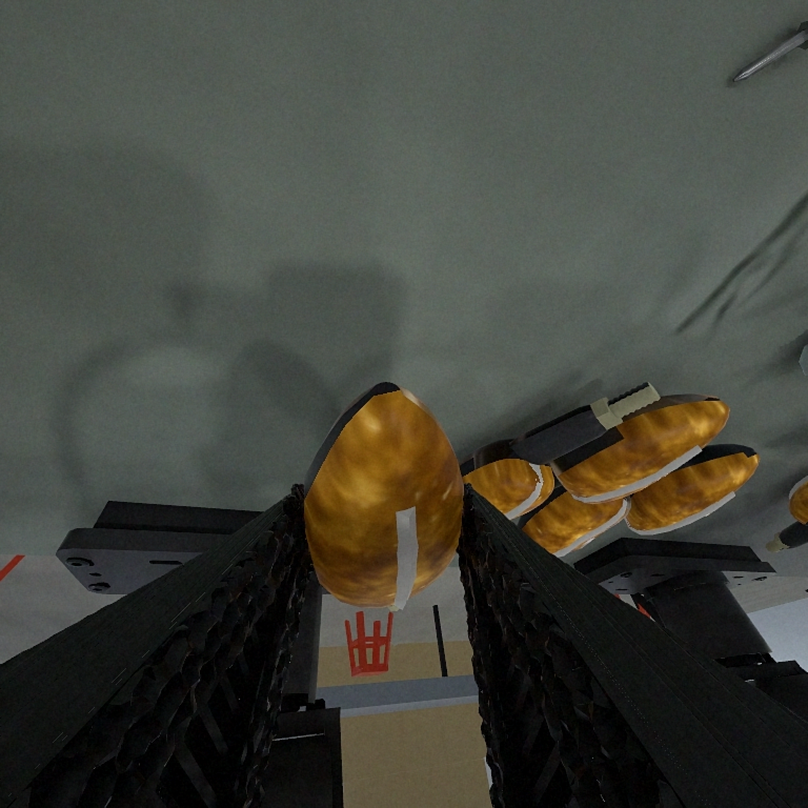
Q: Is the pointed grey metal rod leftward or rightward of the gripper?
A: Right.
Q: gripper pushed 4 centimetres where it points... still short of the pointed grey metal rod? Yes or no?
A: No.
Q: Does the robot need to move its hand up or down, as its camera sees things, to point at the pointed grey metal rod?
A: Up.
